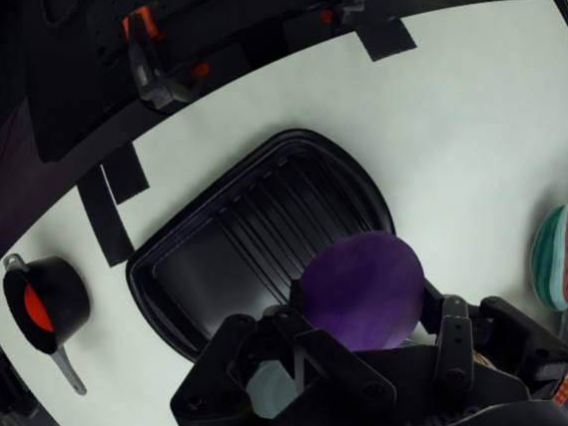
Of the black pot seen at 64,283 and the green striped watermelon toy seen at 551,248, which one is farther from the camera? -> The black pot.
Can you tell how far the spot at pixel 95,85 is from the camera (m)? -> Approx. 0.219m.
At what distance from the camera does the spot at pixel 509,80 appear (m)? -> Approx. 0.196m.
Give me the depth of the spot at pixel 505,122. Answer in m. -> Approx. 0.206m.
